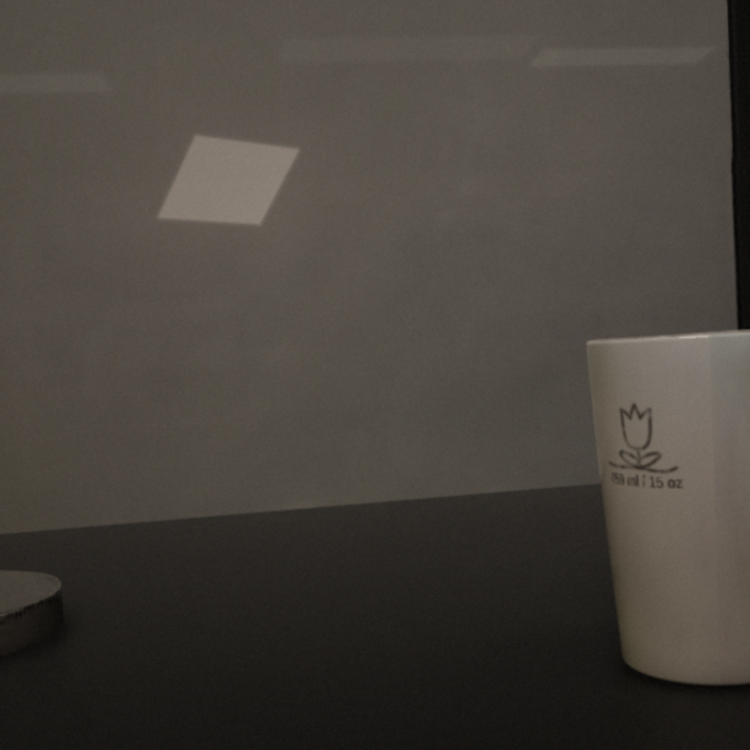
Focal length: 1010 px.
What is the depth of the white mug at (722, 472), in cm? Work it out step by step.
True size ~ 12.8 cm
Endpoints: (713, 331), (737, 686)
Size in pixels = sqrt((737 - 713)**2 + (686 - 331)**2) = 356 px
Distance from the camera = focal length * true size / size in pixels = 1010 * 12.8 / 356 = 36.3 cm
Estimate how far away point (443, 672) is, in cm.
40.0
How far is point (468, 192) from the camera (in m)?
1.309
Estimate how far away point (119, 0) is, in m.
1.235
